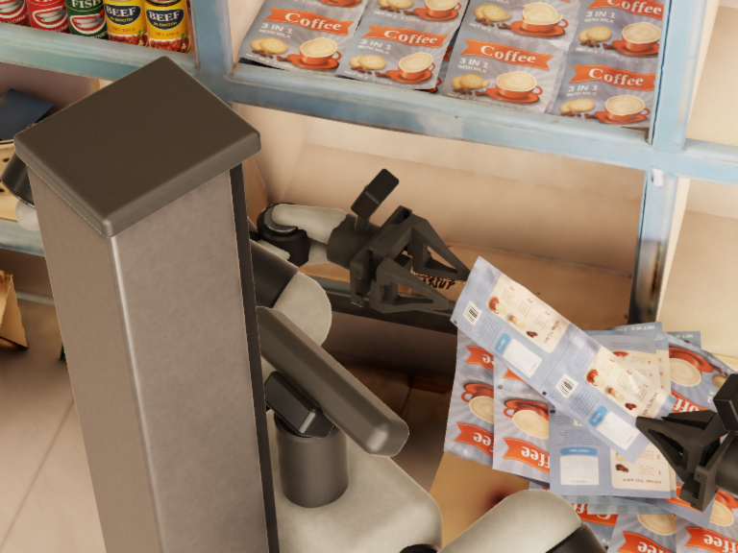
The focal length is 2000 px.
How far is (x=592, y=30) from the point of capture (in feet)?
8.10

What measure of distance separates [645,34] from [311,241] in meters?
0.57

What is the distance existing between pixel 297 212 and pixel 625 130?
457 mm

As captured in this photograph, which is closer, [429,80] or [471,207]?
[429,80]

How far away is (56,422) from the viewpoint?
274.4 cm

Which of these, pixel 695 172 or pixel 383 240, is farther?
pixel 695 172

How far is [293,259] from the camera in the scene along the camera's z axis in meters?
2.12

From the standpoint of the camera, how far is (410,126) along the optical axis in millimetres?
2402

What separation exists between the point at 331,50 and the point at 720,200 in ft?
2.03

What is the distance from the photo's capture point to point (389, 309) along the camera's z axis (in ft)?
6.86

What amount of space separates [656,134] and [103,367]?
1.05m

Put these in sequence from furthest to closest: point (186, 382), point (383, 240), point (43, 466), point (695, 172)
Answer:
point (43, 466)
point (695, 172)
point (383, 240)
point (186, 382)

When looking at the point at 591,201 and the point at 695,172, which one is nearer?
the point at 695,172

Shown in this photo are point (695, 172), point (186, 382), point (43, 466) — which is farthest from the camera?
point (43, 466)

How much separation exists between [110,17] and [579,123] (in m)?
0.59

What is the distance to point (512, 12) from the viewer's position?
249.6cm

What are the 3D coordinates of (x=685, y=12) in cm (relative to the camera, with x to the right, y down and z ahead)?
(34.3, -28.7, 216.9)

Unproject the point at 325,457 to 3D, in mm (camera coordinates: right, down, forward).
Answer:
(-36, 150, 1654)

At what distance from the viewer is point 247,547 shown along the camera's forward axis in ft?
5.28

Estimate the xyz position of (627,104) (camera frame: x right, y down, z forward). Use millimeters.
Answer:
(307, -205, 2380)

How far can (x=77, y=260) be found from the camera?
4.427 ft

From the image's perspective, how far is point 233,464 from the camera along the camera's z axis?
1526 millimetres

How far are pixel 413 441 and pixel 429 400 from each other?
0.242ft
